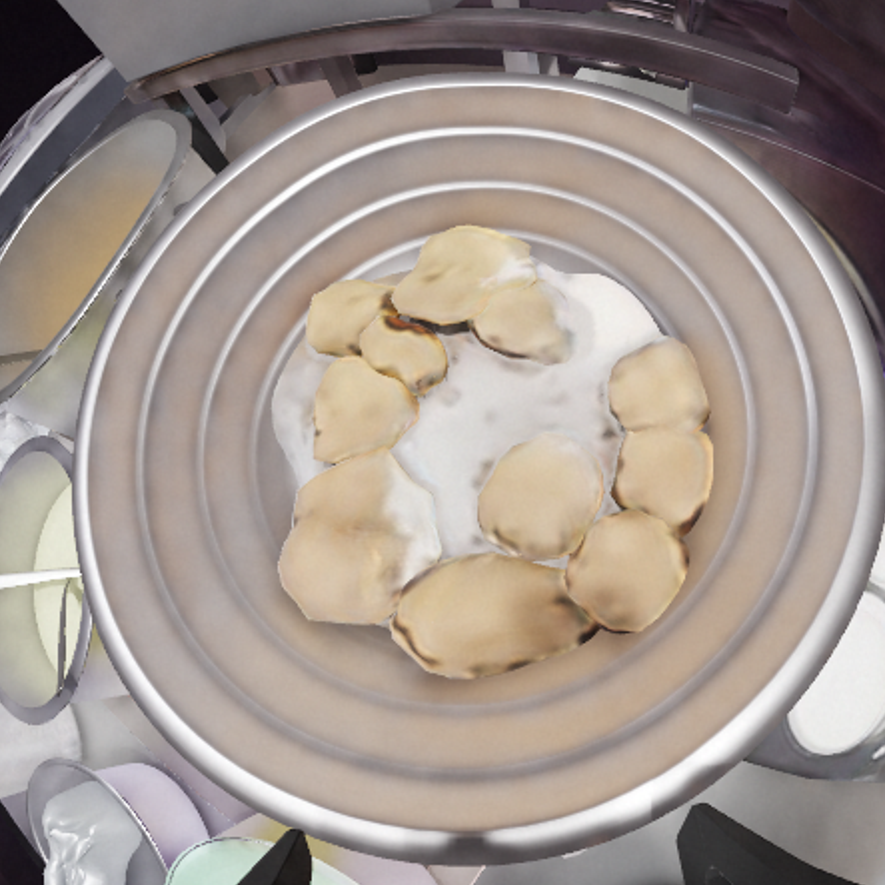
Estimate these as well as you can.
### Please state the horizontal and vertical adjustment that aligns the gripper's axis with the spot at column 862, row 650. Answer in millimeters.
right by 311 millimeters / down by 81 millimeters

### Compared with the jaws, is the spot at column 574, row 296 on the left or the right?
right

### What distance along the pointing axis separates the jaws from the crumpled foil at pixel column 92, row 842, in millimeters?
around 129 millimeters

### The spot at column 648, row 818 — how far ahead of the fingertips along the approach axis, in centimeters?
around 2.3 centimeters

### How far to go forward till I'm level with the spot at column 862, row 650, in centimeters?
around 15.7 centimeters

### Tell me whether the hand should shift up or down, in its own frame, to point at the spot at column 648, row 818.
down

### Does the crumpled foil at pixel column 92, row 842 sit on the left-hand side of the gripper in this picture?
yep

